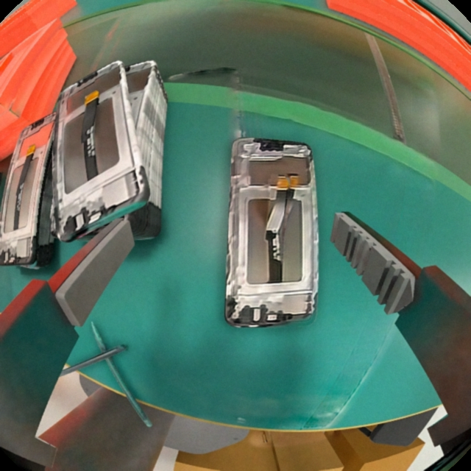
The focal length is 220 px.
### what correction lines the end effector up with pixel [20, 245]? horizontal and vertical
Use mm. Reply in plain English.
196 millimeters to the left and 34 millimeters down should do it.

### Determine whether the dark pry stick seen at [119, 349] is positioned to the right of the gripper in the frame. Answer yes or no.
No.

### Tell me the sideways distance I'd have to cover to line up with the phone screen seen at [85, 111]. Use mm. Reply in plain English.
Roughly 121 millimeters to the left.

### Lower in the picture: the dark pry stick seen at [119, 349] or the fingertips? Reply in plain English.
In the picture, the dark pry stick seen at [119, 349] appears lower than the fingertips.

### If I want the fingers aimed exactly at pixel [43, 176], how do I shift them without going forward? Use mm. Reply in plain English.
You'd go 178 millimeters to the left and 19 millimeters up.

